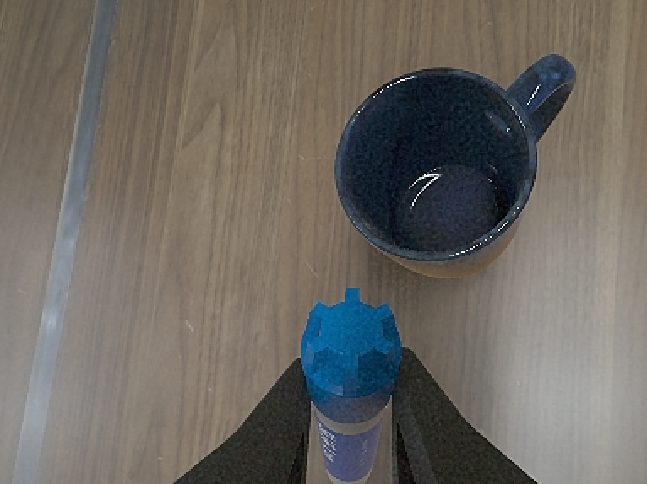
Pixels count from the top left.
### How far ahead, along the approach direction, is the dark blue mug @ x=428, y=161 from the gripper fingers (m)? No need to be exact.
0.22 metres.

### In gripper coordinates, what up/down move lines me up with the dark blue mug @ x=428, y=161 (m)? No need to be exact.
0.04 metres down.

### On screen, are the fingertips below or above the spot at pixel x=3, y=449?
Above.

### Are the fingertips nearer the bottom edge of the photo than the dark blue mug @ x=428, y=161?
Yes.

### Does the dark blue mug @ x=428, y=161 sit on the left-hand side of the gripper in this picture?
No.

